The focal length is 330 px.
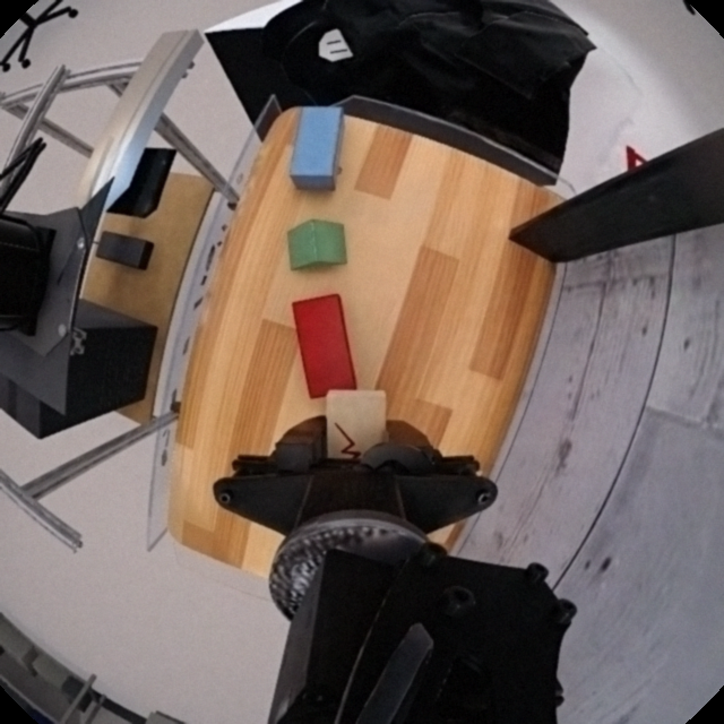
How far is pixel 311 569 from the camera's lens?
0.06m

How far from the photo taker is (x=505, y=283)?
0.23m

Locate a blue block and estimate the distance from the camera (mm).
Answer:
(311, 173), 190 mm

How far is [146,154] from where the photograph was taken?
0.679 feet

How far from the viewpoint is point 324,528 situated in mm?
61

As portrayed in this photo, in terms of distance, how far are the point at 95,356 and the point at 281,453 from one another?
1.591 ft

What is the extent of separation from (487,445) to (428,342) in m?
0.09

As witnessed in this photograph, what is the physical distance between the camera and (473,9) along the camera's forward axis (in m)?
0.20

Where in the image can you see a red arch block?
[324,320]

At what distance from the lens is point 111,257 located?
0.53m

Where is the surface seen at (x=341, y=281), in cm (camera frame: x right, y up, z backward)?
(-1.4, 5.6, -22.7)

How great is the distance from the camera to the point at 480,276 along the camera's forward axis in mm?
228

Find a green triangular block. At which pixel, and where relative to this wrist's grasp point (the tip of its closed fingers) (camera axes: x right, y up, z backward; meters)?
[319,240], offset (-0.025, 0.120, -0.034)

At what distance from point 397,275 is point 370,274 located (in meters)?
0.02

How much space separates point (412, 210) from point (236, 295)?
0.14 meters

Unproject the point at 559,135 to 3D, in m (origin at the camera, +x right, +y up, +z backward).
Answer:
(0.260, 0.299, -0.315)

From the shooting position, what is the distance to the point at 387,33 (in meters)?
0.21

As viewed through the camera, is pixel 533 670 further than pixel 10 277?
No

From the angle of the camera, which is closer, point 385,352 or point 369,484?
point 369,484

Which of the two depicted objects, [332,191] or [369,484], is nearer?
[369,484]
